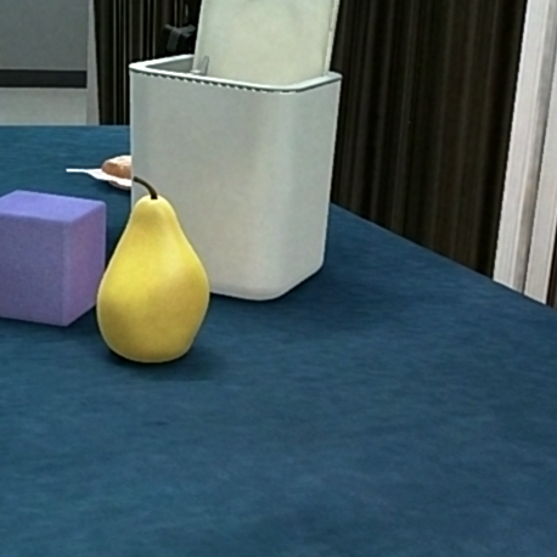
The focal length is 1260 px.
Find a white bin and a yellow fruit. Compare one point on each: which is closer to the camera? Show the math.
White bin: pixel (234, 119), depth ≈ 92.9 cm
Yellow fruit: pixel (158, 296), depth ≈ 80.6 cm
Depths: 80.6 < 92.9
Closer: yellow fruit
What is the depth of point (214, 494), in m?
0.66
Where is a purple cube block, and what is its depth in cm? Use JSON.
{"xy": [16, 248], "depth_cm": 86.9}
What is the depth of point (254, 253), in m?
0.96
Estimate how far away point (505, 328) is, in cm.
97.6
